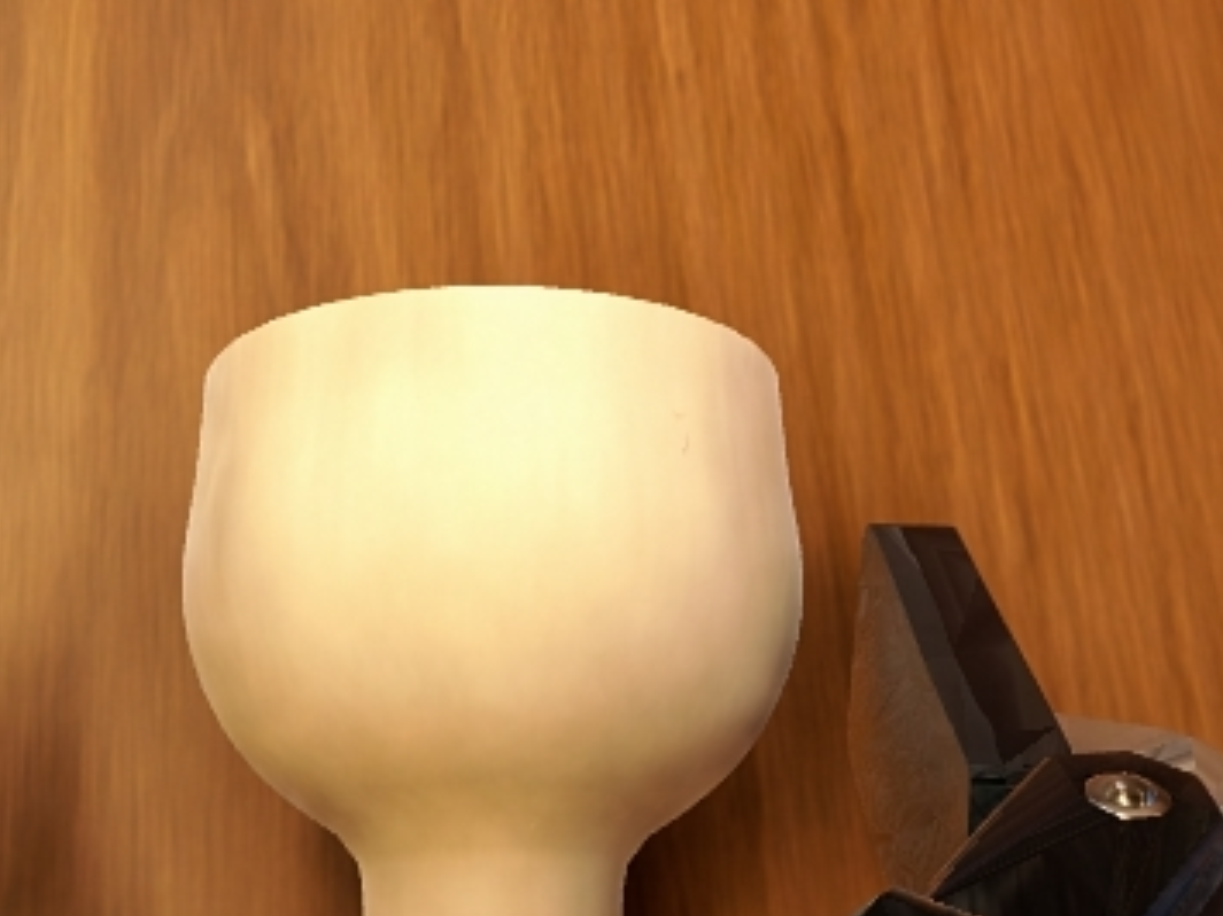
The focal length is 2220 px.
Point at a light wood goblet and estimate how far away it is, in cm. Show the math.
Position in the image: (387, 649)
Opposite edges: (190, 643), (771, 715)
Apparent size = √((771 − 190)² + (715 − 643)²) = 585 px
Real size ≈ 4.3 cm
Depth = focal length × real size / apparent size = 2220 × 4.3 / 585 = 16.3 cm
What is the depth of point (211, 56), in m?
0.226
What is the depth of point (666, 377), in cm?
16.0
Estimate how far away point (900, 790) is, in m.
0.158
